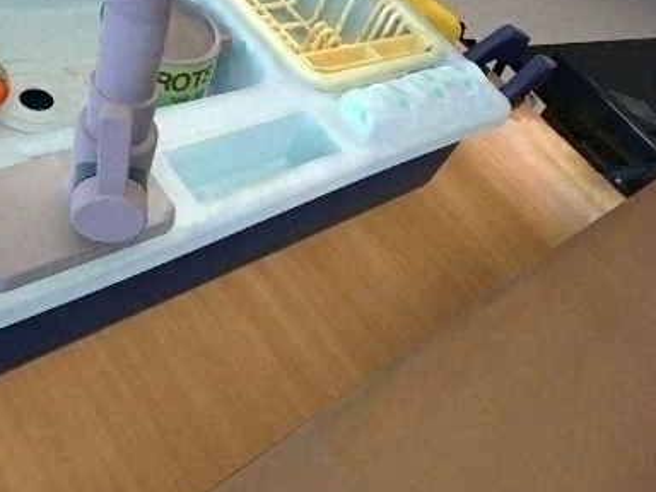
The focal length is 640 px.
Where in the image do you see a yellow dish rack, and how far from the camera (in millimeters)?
(340,74), 363 millimeters

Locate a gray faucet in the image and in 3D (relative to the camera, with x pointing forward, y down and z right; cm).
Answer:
[123,128], at (18.5, -3.5, -6.1)

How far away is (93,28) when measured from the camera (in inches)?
16.03

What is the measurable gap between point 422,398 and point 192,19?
255 mm

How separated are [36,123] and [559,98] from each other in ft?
2.264

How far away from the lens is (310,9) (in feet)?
1.620

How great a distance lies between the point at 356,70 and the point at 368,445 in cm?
22.6

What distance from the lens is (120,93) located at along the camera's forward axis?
0.197m

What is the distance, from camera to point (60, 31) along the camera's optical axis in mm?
394

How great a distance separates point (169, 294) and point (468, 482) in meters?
0.165

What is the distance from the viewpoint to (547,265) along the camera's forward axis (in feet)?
1.048

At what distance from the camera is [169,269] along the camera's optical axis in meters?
0.291

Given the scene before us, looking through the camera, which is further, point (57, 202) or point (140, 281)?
point (140, 281)

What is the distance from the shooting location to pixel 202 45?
35.6 cm

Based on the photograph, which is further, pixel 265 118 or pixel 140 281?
pixel 265 118

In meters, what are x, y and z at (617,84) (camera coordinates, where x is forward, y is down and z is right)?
(0.833, -0.213, 0.378)

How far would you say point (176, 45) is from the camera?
347 millimetres

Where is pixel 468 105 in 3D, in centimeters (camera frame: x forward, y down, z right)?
(40.3, -9.0, 8.9)

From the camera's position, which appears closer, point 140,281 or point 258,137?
point 140,281
